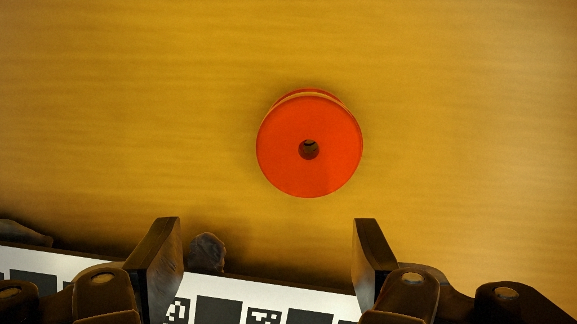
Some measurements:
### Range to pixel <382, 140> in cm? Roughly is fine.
21 centimetres

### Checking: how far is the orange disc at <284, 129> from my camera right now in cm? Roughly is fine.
17 centimetres

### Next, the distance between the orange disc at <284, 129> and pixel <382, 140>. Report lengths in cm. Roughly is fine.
6 centimetres

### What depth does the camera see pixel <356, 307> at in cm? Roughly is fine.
20 centimetres

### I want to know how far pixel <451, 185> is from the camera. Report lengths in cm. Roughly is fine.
21 centimetres

